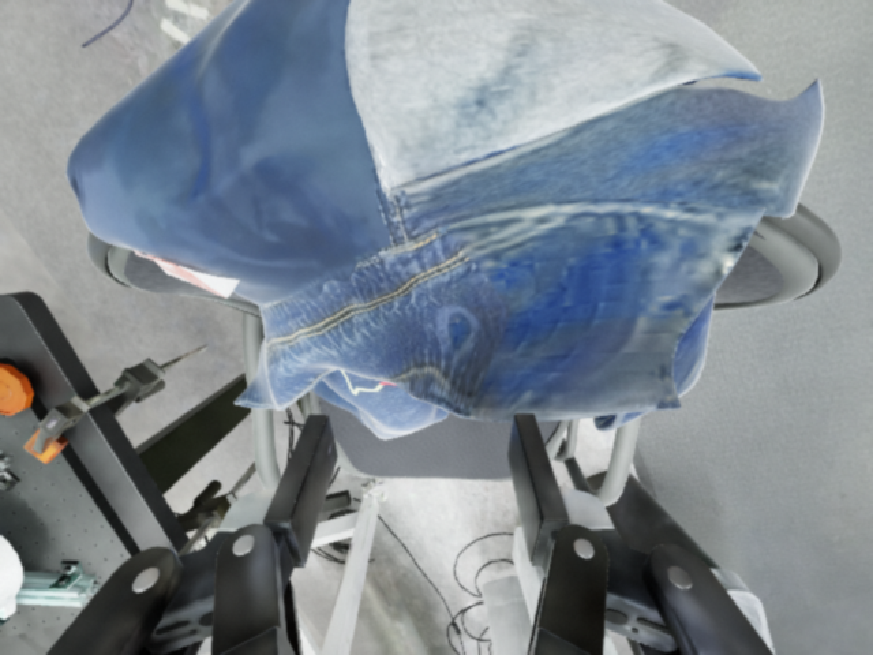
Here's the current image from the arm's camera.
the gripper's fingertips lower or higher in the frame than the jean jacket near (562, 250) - Lower.
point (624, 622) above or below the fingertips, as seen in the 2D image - Below.
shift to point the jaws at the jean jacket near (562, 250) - 0.054 m right / 0.053 m up.
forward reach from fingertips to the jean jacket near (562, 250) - 0.039 m.
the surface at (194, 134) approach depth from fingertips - 0.056 m.
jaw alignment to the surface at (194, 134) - 0.085 m left / 0.091 m up.
